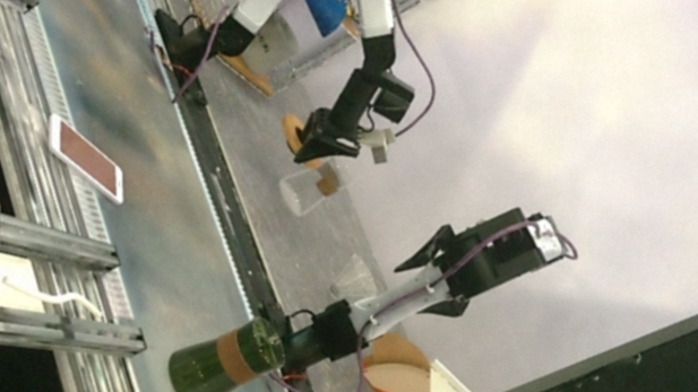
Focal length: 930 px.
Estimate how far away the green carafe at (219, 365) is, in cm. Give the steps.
Real span ~ 15.4 cm
Edge pixels: (174, 388), (278, 336)
Span in the image = sqrt((278 - 174)**2 + (388 - 336)**2) = 116 px
Distance = focal length * real span / span in the image = 930 * 15.4 / 116 = 123.5 cm
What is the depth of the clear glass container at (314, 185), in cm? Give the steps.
Real span ~ 15.4 cm
Edge pixels: (284, 201), (348, 169)
Span in the image = sqrt((348 - 284)**2 + (201 - 169)**2) = 72 px
Distance = focal length * real span / span in the image = 930 * 15.4 / 72 = 198.9 cm
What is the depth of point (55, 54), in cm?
132.8
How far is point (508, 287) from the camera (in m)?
2.190
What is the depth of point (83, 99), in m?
1.339
